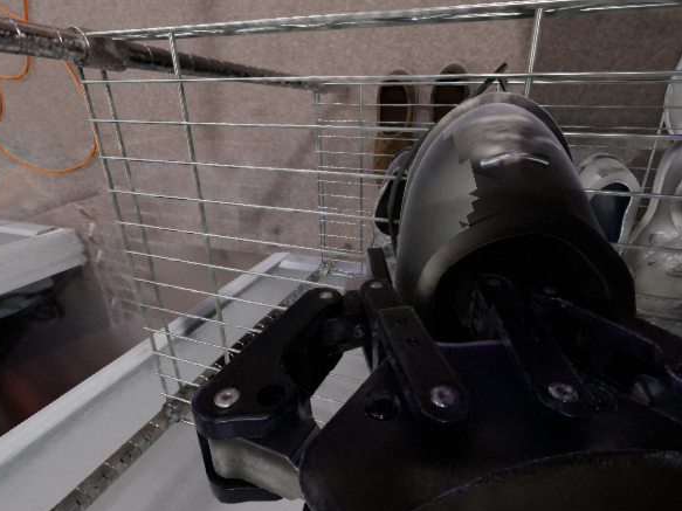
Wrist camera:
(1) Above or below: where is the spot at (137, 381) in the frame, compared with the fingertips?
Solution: below
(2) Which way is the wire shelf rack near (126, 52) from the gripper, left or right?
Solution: left
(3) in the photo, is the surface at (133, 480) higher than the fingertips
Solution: no
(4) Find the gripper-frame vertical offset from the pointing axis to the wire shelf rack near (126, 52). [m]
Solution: 0.121 m up
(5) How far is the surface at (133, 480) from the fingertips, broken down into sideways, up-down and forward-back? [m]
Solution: 0.280 m to the left, 0.319 m down, 0.129 m forward
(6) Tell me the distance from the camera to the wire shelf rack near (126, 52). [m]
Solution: 0.289 m
